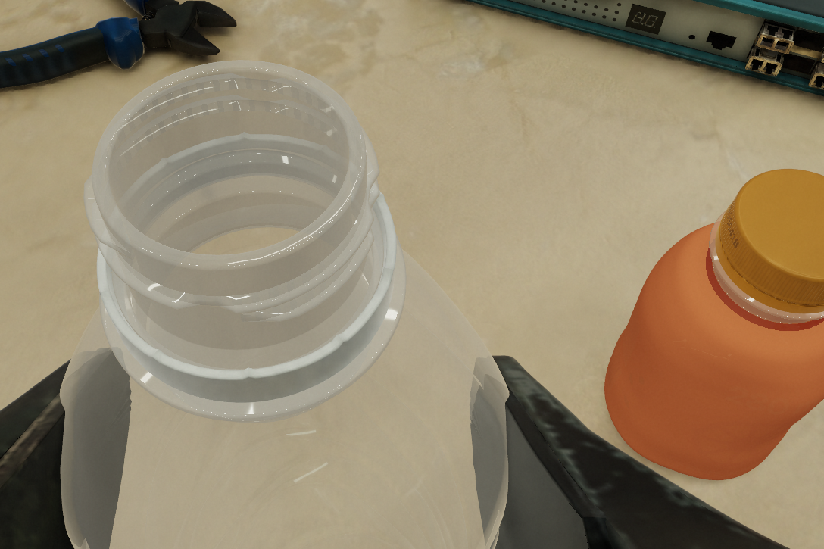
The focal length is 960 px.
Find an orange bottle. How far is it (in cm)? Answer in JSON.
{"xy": [719, 350], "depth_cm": 28.4}
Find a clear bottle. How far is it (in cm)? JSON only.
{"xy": [225, 334], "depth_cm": 8.8}
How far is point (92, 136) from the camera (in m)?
0.436
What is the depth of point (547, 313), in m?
0.383
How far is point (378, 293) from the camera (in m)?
0.094
